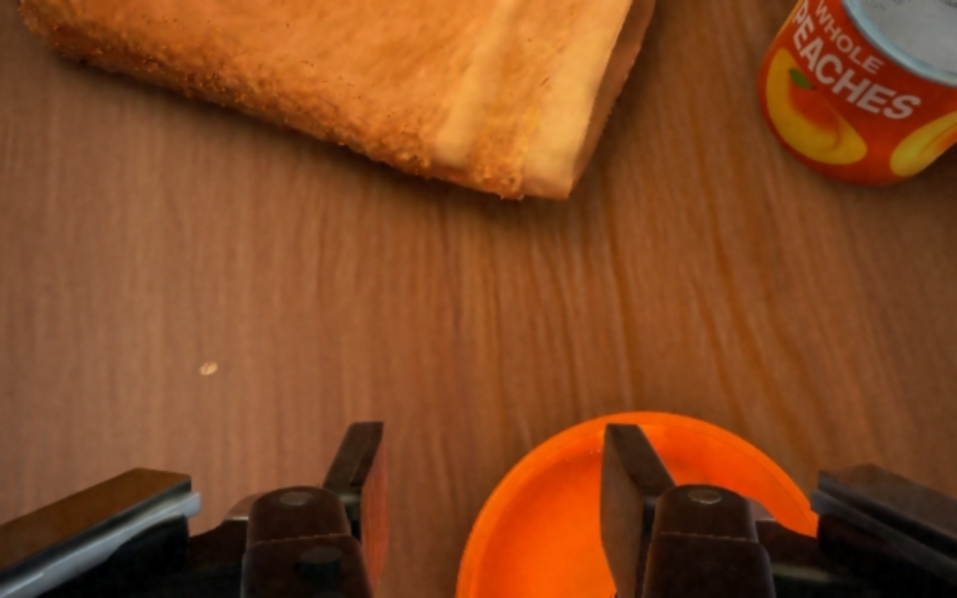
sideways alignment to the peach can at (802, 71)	Right 9.0 centimeters.
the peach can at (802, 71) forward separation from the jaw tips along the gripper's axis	11.0 centimeters.
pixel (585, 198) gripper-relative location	Right 2.9 centimeters, up 4.7 centimeters, forward 11.7 centimeters.
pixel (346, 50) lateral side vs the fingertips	Left.
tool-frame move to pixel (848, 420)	Right 10.2 centimeters, down 1.5 centimeters, forward 9.1 centimeters.
